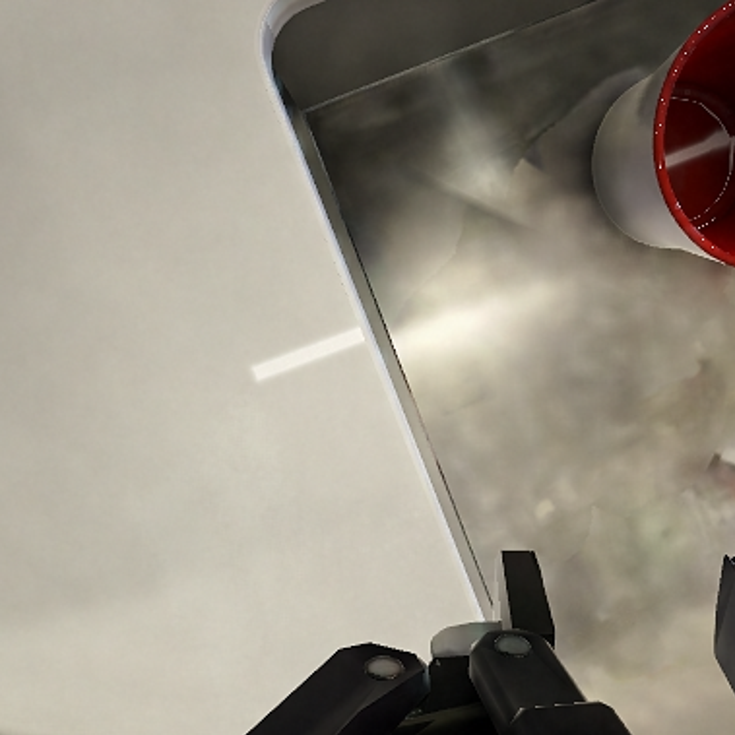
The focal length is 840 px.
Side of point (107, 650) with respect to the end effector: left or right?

Looks like left.

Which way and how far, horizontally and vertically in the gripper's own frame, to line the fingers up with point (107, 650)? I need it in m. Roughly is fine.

Go 0.13 m left and 0.04 m down.

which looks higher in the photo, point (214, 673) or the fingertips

The fingertips are higher in the photo.

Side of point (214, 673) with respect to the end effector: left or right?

Looks like left.

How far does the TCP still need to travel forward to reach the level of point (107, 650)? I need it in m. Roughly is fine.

Point (107, 650) is 0.06 m ahead.

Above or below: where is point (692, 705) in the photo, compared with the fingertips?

Point (692, 705) appears below the fingertips in the photo.

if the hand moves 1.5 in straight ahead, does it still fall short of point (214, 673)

yes

